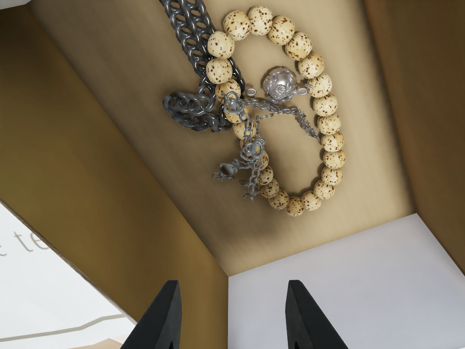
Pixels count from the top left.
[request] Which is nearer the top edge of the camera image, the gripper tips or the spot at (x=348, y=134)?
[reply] the spot at (x=348, y=134)
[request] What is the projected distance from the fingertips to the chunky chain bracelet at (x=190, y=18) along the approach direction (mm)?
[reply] 72 millimetres
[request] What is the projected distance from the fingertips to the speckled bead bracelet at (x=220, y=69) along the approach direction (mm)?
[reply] 59 millimetres
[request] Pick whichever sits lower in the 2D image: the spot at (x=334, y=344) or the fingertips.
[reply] the spot at (x=334, y=344)
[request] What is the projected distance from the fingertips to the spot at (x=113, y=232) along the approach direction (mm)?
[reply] 28 millimetres
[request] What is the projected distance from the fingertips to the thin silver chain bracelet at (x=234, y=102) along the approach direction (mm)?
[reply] 58 millimetres
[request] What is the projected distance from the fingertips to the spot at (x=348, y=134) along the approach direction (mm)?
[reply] 77 millimetres
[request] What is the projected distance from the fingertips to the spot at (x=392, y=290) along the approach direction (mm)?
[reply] 38 millimetres
